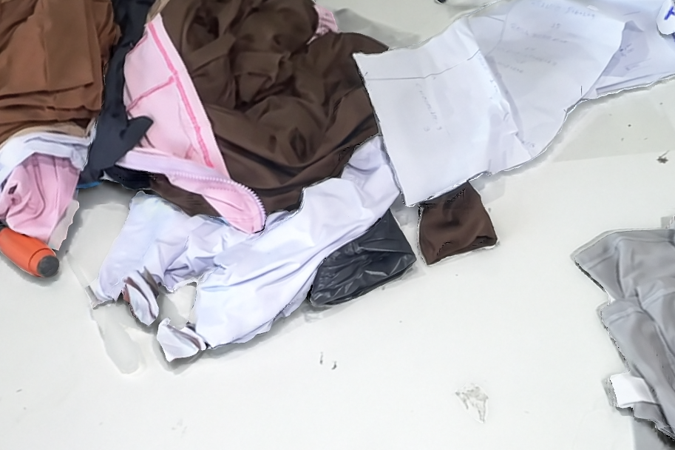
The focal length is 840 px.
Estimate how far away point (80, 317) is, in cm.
80.2
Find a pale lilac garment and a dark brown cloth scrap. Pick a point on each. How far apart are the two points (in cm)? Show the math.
Pale lilac garment: pixel (257, 264), depth ≈ 76.0 cm
Dark brown cloth scrap: pixel (463, 208), depth ≈ 84.9 cm
Difference in the image plane ≈ 20.4 cm
Depth difference = 84.9 - 76.0 = 8.9 cm
Total distance = √(difference in the image plane² + depth difference²) = √(20.4² + 8.9²) = 22.3 cm
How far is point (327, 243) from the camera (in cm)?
76.5
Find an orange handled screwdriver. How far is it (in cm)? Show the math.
Pixel: (28, 256)
Opposite edges: (19, 267), (32, 237)
Size in the image = √((32 - 19)² + (267 - 237)²) = 33 px
Real size ≈ 3.2 cm
Distance from the camera = focal length × real size / size in the image = 840 × 3.2 / 33 = 81.5 cm
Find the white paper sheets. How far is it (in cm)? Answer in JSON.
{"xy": [562, 52], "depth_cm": 97.1}
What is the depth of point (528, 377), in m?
0.726
